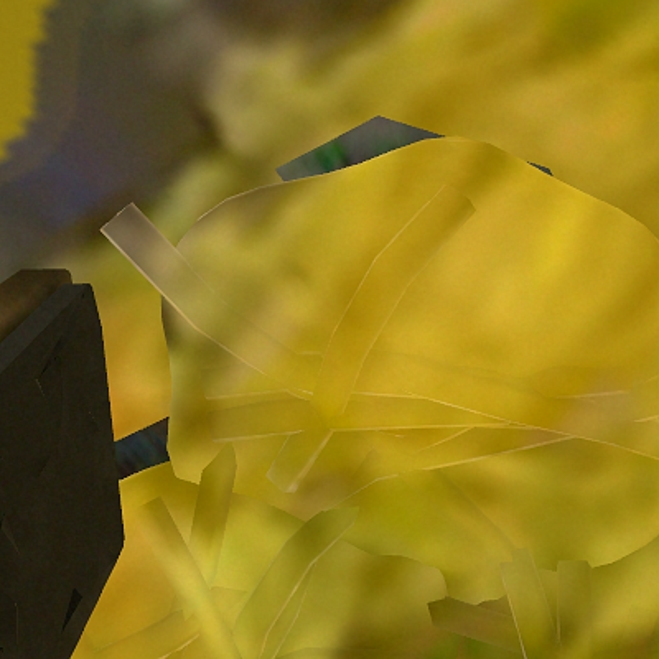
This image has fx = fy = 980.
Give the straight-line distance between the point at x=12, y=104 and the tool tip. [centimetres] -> 5 cm.
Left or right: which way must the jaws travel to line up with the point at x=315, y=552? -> Left.
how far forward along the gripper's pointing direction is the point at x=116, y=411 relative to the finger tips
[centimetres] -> 2 cm.
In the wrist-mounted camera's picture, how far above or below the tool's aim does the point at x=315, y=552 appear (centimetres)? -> Down 2 cm.
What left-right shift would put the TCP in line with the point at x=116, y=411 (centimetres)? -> Left 3 cm.
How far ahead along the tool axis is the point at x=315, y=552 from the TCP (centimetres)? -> 1 cm.
